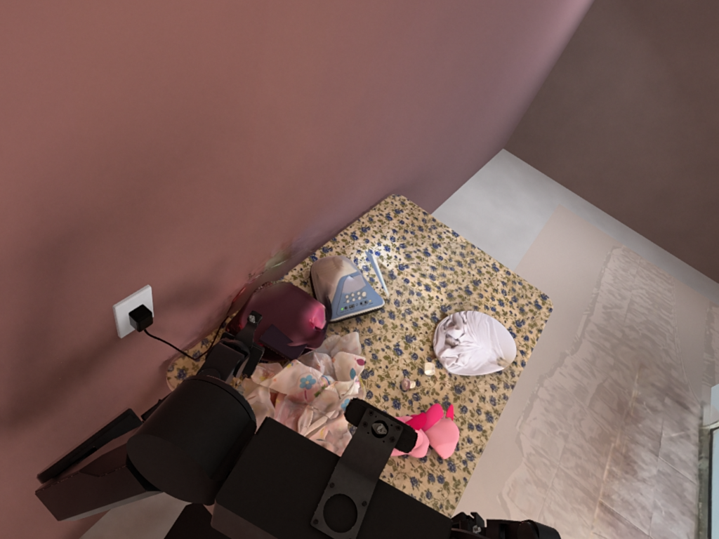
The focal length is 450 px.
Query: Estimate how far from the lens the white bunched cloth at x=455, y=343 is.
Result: About 145.8 cm.
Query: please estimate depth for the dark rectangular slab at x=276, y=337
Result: About 119.9 cm.
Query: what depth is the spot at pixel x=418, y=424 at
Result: About 119.2 cm.
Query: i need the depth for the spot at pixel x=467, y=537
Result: About 54.6 cm.
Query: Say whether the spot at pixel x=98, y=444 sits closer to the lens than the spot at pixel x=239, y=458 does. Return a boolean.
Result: False
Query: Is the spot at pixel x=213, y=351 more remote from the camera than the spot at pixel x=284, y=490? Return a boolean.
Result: True
